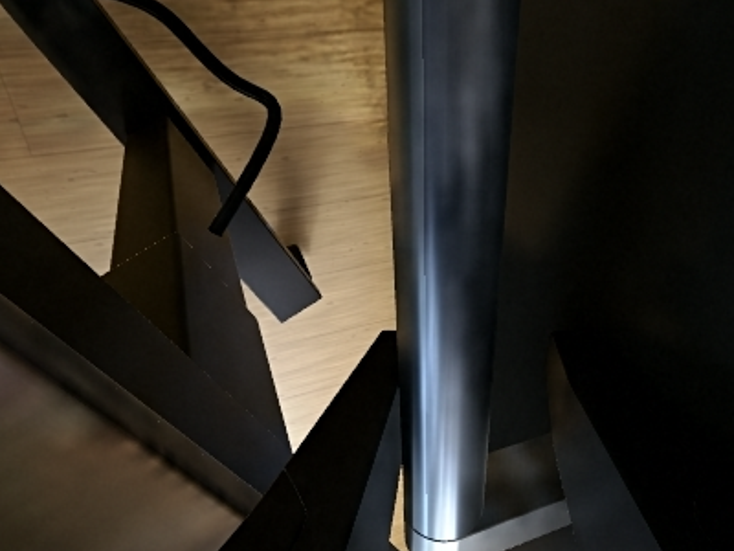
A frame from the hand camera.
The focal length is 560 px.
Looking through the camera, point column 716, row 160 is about 61 millimeters away.
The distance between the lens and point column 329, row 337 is 1102 millimeters.
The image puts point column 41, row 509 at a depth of 173 millimeters.
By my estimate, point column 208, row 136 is 857 millimeters from the camera.
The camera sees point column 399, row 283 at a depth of 72 millimeters.
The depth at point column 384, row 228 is 1015 millimeters.
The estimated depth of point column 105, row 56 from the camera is 636 millimeters.
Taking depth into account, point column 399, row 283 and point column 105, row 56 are 672 millimeters apart.
